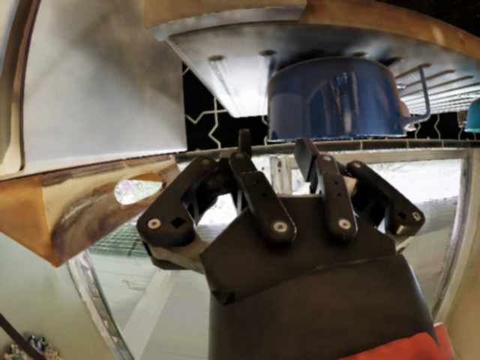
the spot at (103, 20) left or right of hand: left
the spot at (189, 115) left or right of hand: left
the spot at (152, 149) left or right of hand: left
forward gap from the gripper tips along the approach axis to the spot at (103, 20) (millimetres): 47
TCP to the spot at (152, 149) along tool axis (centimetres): 9
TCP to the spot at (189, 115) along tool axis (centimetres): 36
